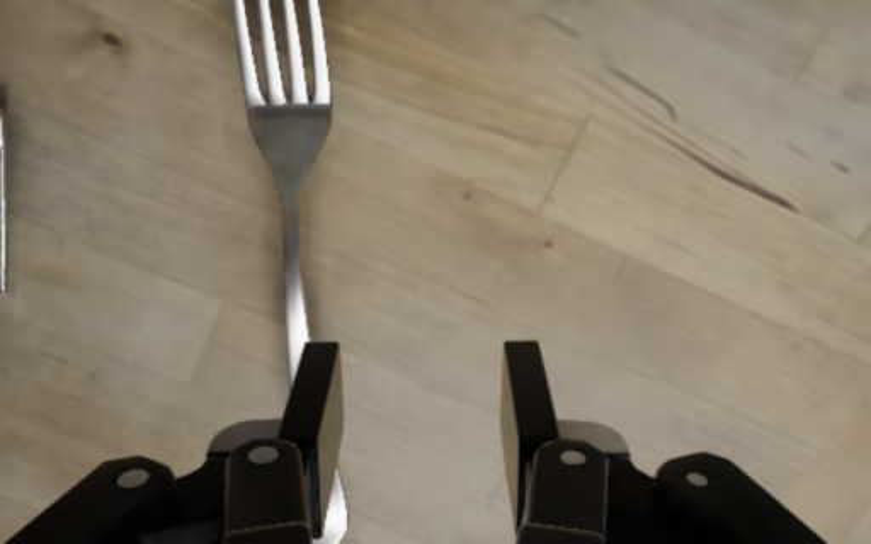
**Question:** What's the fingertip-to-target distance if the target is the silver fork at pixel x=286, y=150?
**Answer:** About 10.1cm from the silver fork at pixel x=286, y=150.

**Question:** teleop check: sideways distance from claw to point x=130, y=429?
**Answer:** Roughly 10.0cm left.

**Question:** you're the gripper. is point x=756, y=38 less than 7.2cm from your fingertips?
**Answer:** No.

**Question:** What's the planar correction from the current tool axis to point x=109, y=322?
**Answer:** You'd move 10.1cm left and 3.3cm down.

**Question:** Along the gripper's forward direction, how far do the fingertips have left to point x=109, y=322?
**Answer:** 9.1cm in the pointing direction.

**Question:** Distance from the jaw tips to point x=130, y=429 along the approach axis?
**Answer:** Approx. 8.8cm.

